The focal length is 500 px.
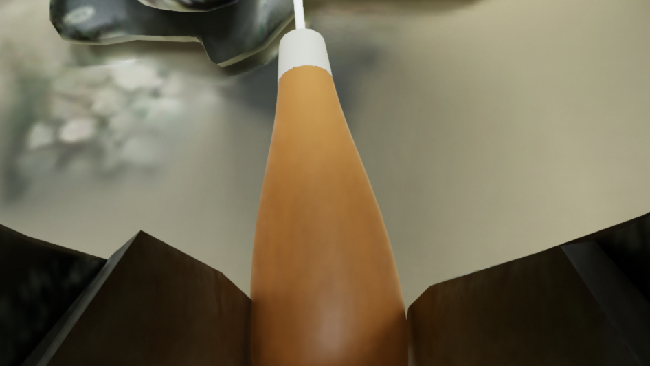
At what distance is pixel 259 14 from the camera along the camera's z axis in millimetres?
225

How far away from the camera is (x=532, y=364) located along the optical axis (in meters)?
0.033

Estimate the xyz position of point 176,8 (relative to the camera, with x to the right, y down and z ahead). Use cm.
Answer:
(-5.8, -6.8, 19.6)

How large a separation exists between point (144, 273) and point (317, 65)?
7.8 cm

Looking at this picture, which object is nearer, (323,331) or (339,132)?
(323,331)

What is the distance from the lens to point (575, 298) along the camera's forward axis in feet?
0.089

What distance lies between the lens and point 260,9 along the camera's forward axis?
8.84 inches

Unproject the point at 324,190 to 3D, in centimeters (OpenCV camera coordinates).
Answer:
(0.0, 0.1, 8.3)

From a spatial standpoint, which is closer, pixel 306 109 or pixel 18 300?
pixel 18 300

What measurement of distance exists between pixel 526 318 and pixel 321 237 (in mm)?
46

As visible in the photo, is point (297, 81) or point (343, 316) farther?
point (297, 81)

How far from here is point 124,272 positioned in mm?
32

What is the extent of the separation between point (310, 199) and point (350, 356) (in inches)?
1.00

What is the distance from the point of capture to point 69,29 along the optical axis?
226mm

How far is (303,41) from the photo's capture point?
0.109 metres

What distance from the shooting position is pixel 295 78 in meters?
0.103

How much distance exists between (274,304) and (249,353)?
0.035 ft

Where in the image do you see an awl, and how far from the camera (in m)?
[332,328], 0.070 m
